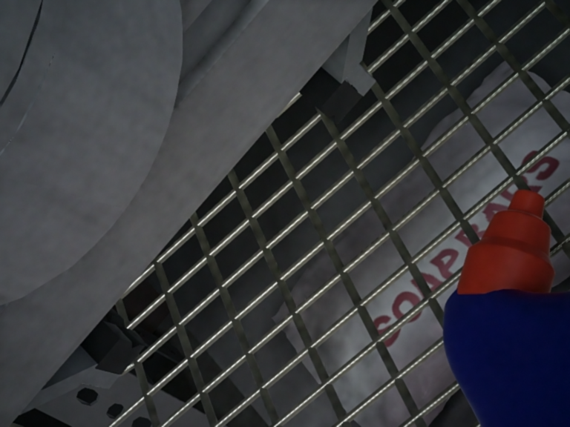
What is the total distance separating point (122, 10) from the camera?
0.227 m

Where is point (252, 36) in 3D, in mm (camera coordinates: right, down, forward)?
(-6, -34, 290)

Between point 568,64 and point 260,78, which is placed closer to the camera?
point 260,78

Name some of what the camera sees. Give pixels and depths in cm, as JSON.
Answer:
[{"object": "silver wire shopping cart", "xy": [247, 209], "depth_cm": 59.9}]

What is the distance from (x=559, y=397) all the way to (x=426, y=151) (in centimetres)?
15.3

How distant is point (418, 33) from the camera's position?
3.476 feet

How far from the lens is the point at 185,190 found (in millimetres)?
311

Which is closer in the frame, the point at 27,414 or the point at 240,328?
the point at 240,328

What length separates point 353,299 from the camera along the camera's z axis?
0.543 m

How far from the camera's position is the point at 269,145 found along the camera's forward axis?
3.625 ft

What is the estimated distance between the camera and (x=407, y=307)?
89.6cm

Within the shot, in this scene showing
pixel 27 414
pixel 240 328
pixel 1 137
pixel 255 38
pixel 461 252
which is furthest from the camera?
pixel 27 414

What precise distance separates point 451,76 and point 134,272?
72.4 cm

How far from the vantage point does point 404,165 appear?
3.314ft

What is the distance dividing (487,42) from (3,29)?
0.838 metres

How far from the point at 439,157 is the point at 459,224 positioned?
1.369 ft

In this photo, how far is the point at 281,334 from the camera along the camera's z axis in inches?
39.78

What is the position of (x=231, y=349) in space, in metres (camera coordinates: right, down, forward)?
(-0.037, 0.094, 1.034)
